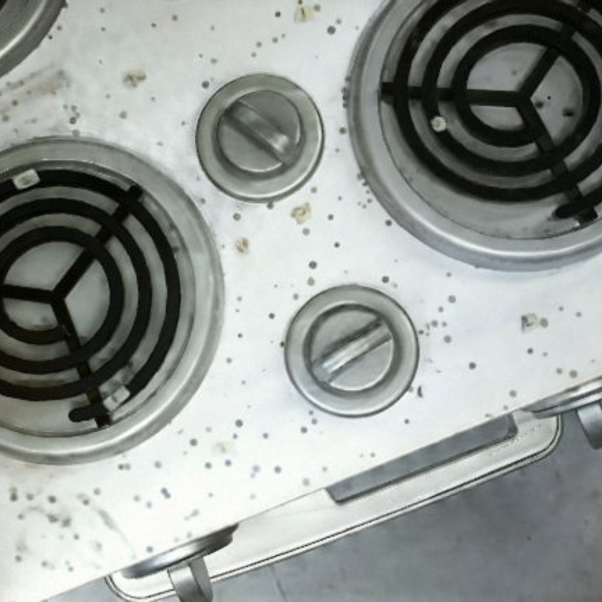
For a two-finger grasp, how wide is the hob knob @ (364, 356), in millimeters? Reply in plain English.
Measured across, the hob knob @ (364, 356) comes to 34 millimeters.
